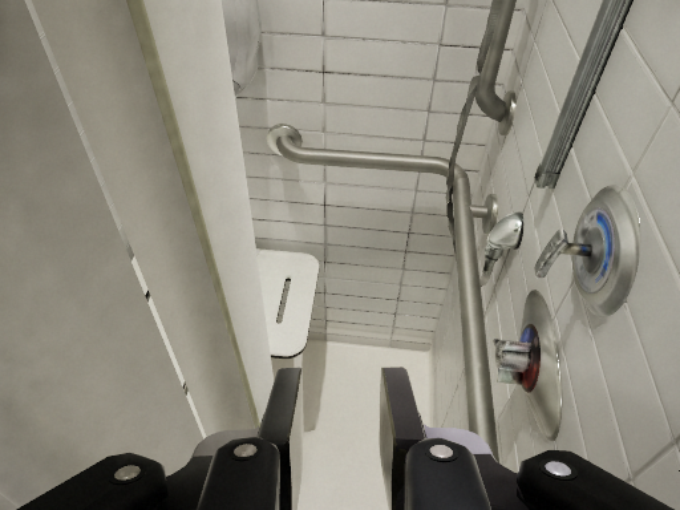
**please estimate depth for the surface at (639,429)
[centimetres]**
It's 42.6 centimetres away.

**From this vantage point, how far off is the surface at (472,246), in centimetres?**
Around 94.2 centimetres.

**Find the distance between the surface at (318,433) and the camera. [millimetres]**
Approximately 1586 millimetres.

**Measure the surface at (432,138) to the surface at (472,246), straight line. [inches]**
Roughly 12.8 inches.

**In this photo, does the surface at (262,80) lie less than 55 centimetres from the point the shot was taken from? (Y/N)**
N

